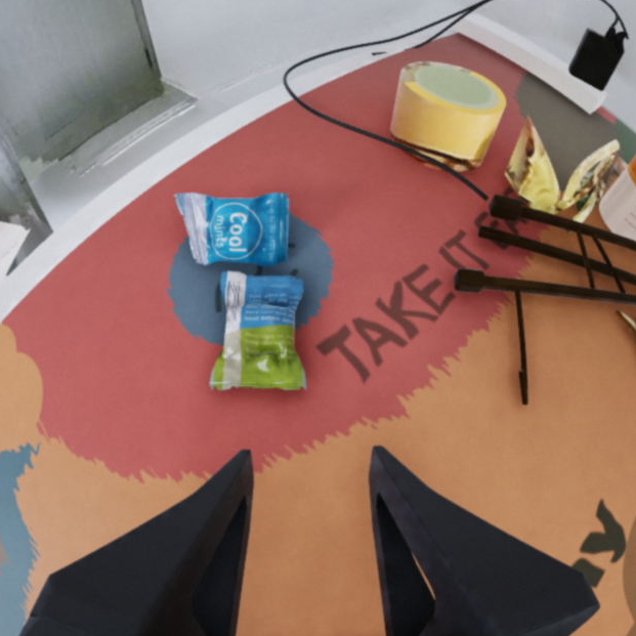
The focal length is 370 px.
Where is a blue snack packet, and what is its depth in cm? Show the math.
Position in the image: (252, 224)
Opposite edges: (231, 198), (231, 261)
Span in the image = 261 - 198 = 63 px
True span: about 3.3 cm
Distance from the camera = focal length * true span / span in the image = 370 * 3.3 / 63 = 19.4 cm
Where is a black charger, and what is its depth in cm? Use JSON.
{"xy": [603, 61], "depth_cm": 24.0}
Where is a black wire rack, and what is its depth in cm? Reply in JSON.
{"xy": [466, 278], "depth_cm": 17.5}
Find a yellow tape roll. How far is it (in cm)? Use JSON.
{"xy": [467, 123], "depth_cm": 19.2}
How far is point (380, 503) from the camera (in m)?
0.09
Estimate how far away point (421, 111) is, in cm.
19.8
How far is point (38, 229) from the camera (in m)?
0.53
